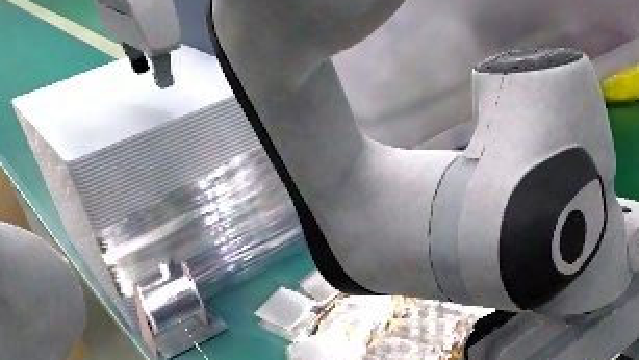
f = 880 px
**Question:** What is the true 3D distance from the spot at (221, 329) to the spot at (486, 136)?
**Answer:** approximately 61.4 cm

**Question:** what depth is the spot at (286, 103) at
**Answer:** approximately 48.1 cm

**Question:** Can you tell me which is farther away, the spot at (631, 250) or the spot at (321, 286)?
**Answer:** the spot at (321, 286)

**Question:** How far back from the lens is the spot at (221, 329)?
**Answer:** approximately 106.1 cm

